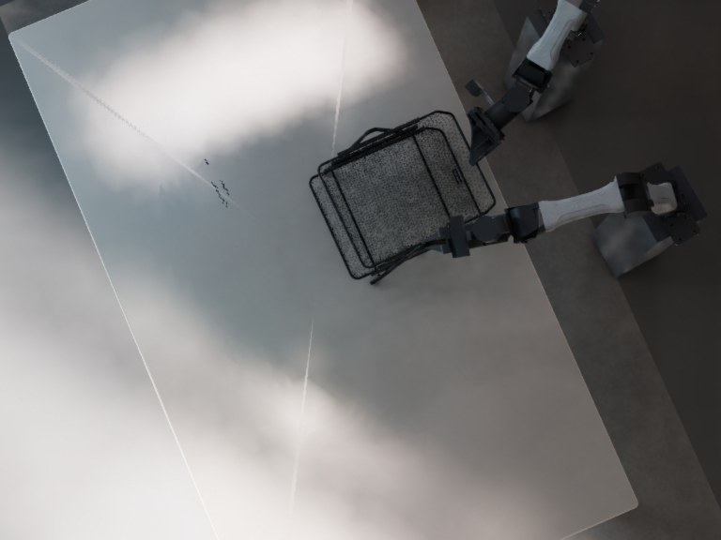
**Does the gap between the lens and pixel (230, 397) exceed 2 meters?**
Yep.

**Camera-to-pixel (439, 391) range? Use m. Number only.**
4.63

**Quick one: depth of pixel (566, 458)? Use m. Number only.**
4.61

